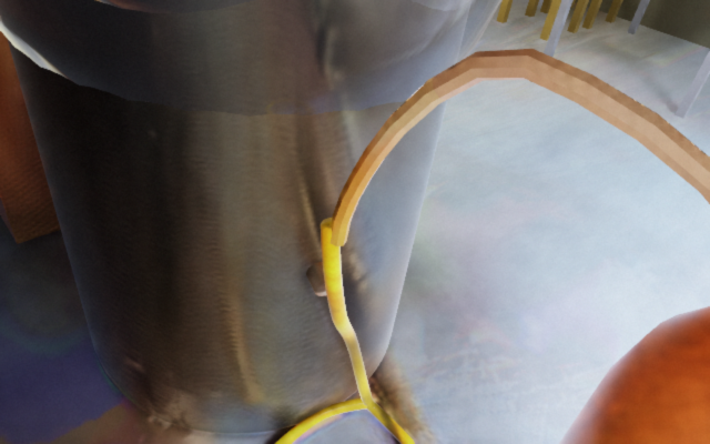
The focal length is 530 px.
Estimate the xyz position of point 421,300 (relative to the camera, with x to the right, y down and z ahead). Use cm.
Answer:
(12.8, 15.1, 102.8)

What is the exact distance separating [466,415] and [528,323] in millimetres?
258

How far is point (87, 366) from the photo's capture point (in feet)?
2.71

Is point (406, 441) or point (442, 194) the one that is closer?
point (406, 441)

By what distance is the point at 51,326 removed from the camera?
878mm

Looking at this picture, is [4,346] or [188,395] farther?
[4,346]

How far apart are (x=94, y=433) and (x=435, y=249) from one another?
2.353 feet

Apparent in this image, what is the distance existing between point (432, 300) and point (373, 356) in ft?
0.79

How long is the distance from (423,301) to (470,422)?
0.26 metres

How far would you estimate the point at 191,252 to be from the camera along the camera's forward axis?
1.810 ft

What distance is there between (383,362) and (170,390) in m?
0.35

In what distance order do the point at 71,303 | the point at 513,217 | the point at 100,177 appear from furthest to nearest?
the point at 513,217 → the point at 71,303 → the point at 100,177

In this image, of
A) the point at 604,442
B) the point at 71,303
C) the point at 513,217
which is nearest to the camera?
the point at 604,442

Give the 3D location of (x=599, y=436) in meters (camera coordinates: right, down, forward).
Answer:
(0.171, 0.150, 0.371)

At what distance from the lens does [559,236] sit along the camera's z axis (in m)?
1.24

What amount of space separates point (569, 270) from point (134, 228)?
92.5 centimetres

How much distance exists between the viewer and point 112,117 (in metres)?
0.47

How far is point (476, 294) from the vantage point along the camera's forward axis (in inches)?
41.66

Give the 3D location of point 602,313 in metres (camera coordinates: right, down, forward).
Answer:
(0.494, 0.183, 1.059)

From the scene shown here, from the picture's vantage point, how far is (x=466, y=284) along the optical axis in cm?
107.7

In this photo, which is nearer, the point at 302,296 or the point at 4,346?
the point at 302,296

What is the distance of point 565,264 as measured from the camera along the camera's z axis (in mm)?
1165

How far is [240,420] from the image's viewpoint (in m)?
0.75
